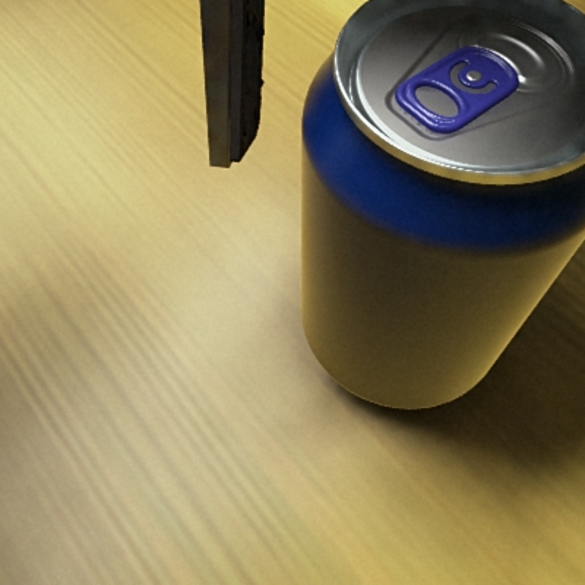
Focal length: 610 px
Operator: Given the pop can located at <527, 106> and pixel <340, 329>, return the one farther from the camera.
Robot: pixel <340, 329>
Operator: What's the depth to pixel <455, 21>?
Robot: ~12.3 cm
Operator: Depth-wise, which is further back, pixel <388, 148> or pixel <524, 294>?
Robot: pixel <524, 294>
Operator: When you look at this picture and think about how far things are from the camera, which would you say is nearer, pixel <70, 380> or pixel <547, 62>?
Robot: pixel <547, 62>
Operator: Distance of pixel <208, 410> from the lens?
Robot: ~20.2 cm
